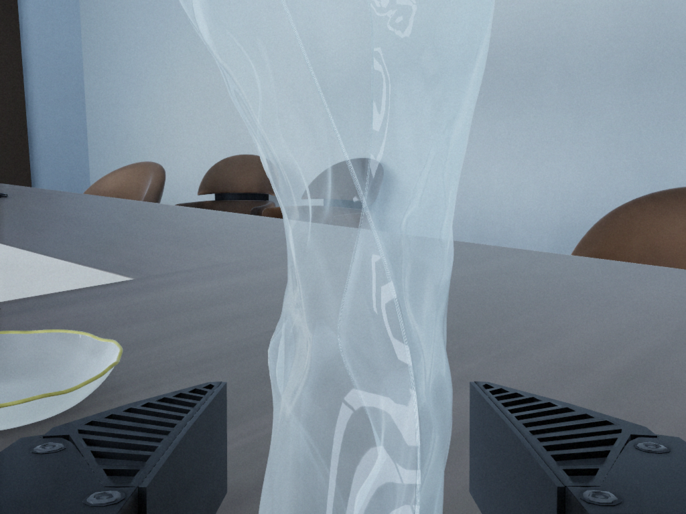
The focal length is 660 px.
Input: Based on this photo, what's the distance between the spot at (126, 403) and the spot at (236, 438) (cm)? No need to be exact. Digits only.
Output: 10
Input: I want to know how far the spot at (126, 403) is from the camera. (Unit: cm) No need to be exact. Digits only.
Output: 45
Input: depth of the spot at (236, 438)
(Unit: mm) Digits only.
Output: 394
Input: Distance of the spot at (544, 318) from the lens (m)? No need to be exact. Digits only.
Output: 0.67
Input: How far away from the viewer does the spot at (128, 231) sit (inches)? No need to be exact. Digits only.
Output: 49
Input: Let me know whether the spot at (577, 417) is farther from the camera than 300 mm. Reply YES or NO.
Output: NO
